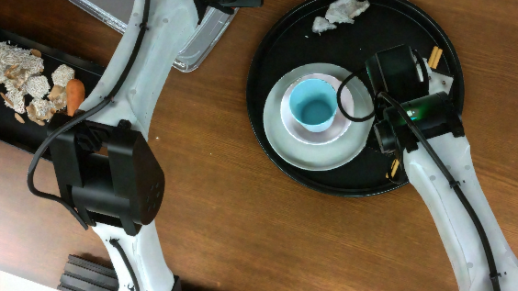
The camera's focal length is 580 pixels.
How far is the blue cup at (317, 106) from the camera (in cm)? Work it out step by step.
Actual span ≈ 8.0 cm
Endpoints: (296, 85), (332, 121)
Span in pixels = √((332 − 296)² + (121 − 85)²) = 51 px
Depth = focal length × actual span ÷ span in pixels = 580 × 8.0 ÷ 51 = 91.0 cm
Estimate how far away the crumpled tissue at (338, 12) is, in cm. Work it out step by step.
Actual span ≈ 9.7 cm
Endpoints: (315, 19), (369, 4)
Span in pixels = √((369 − 315)² + (19 − 4)²) = 56 px
Depth = focal length × actual span ÷ span in pixels = 580 × 9.7 ÷ 56 = 100.5 cm
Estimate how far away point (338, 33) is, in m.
1.01
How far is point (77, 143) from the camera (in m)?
0.60
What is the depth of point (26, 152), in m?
1.04
